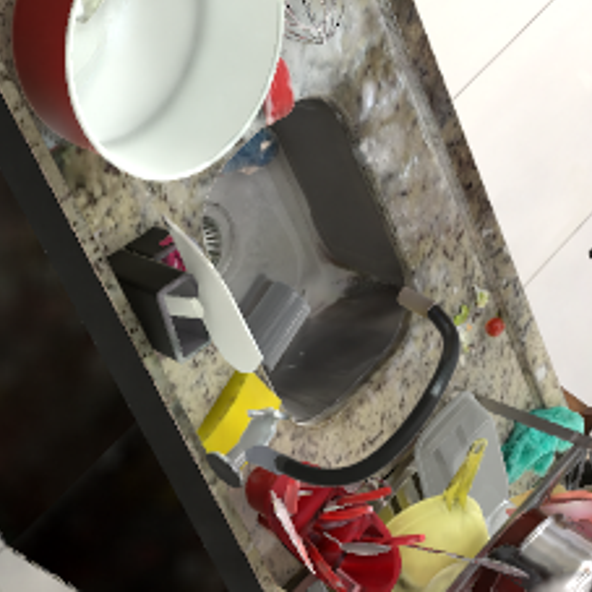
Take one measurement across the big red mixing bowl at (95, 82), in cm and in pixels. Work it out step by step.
True span ≈ 31.7 cm
Edges: (10, 39), (281, 39)
Span in pixels = 281 - 10 = 271 px
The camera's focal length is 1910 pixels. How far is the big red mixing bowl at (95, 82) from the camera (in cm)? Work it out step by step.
Distance from the camera = focal length * true span / span in pixels = 1910 * 31.7 / 271 = 223.4 cm
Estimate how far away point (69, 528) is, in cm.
314.6
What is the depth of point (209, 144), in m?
2.158
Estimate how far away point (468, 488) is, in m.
2.564
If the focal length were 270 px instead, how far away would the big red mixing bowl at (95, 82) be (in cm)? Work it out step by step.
Distance from the camera = focal length * true span / span in pixels = 270 * 31.7 / 271 = 31.6 cm
